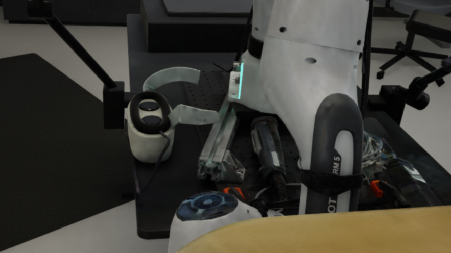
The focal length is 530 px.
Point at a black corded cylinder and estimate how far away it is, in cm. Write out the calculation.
Position in the image: (262, 137)
Opposite edges: (260, 161), (283, 156)
Size in the image = sqrt((283 - 260)^2 + (161 - 156)^2) = 24 px
True size ≈ 4.2 cm
Distance = focal length * true size / size in the image = 530 * 4.2 / 24 = 92.8 cm
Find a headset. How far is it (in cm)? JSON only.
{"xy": [148, 124], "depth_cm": 97.4}
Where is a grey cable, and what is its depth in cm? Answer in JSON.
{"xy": [369, 150], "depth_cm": 94.0}
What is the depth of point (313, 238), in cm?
37.9
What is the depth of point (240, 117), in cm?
106.9
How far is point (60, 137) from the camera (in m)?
2.451
